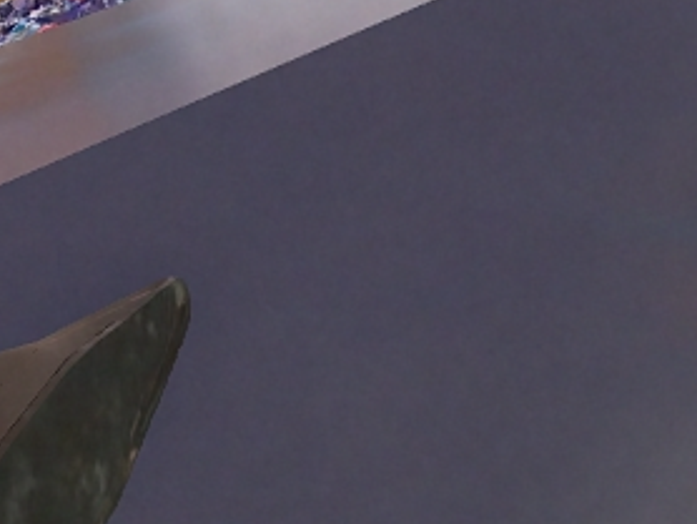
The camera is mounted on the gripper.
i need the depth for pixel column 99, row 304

Around 17.2 centimeters.

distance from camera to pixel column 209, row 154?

17.7 centimeters.

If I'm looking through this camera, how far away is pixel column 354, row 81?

It's roughly 19.1 centimeters from the lens.

